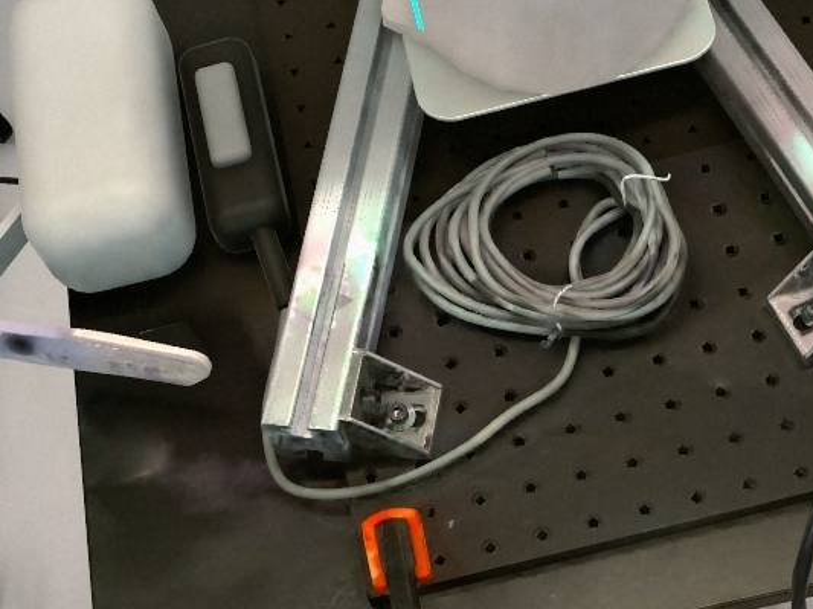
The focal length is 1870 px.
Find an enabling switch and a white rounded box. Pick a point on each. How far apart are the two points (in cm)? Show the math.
Enabling switch: at (226, 95), depth ≈ 100.9 cm
White rounded box: at (72, 110), depth ≈ 97.2 cm
Offset across the image ≈ 7.6 cm
Depth offset = 100.9 - 97.2 = 3.7 cm
Straight-line distance = √(offset across the image² + depth offset²) = √(7.6² + 3.7²) = 8.5 cm
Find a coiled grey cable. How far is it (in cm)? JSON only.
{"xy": [598, 310], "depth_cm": 91.7}
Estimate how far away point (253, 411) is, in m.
0.966
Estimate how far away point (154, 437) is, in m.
0.967
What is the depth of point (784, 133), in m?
0.936
